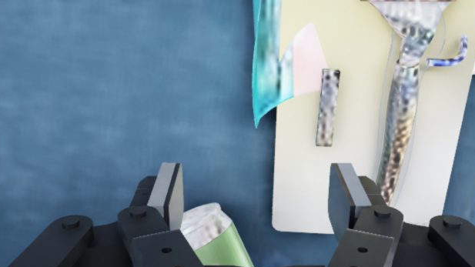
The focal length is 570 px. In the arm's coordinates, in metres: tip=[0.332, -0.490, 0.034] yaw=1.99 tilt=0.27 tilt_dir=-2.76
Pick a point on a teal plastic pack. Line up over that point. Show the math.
Teal plastic pack: pixel (296, 65)
Going straight down, the gripper lands at: (248, 155)
Error right in the image ≈ 0.022 m
Error up in the image ≈ 0.048 m
Image right, in the arm's axes = (cos(yaw), sin(yaw)) = (cos(1.99), sin(1.99)) = (-0.407, 0.913)
Image up, in the arm's axes = (-sin(yaw), cos(yaw)) = (-0.913, -0.407)
Move = error right * image right + error up * image up = 0.022 * (-0.407, 0.913) + 0.048 * (-0.913, -0.407) = (-0.053, 0.001) m
Target = tip + move = (0.332, -0.490) + (-0.053, 0.001) = (0.279, -0.489) m
Distance to move = sqrt((-0.053)^2 + 0.001^2) = 0.053 m
Lined up to begin with (within 0.02 m)? 0.053 >= 0.02, so no
